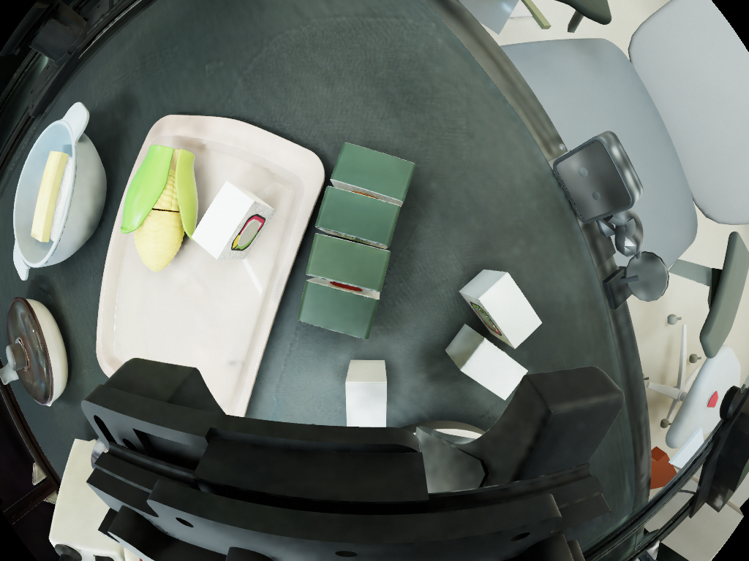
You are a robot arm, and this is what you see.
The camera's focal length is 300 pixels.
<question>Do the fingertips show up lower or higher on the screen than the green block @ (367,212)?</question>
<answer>lower</answer>
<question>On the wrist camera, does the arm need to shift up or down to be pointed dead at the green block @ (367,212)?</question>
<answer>up</answer>
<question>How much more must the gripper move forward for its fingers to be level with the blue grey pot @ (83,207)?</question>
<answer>approximately 4.3 centimeters</answer>
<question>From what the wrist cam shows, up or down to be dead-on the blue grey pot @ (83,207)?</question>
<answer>up</answer>
